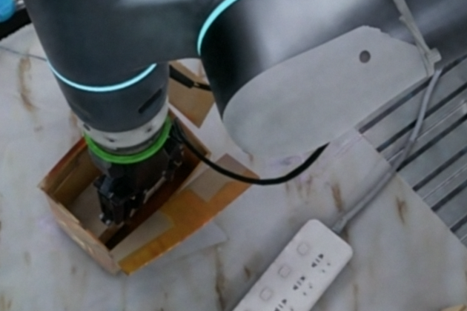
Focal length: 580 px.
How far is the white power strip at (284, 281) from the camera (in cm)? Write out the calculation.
Physical size ≈ 7.8 cm
Opposite edges: (268, 268), (313, 305)
Apparent size = √((313 − 268)² + (305 − 268)²) = 58 px
Depth = focal length × physical size ÷ apparent size = 580 × 7.8 ÷ 58 = 78.0 cm
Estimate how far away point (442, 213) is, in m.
0.86
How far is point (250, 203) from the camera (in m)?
0.86
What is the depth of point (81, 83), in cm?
44.5
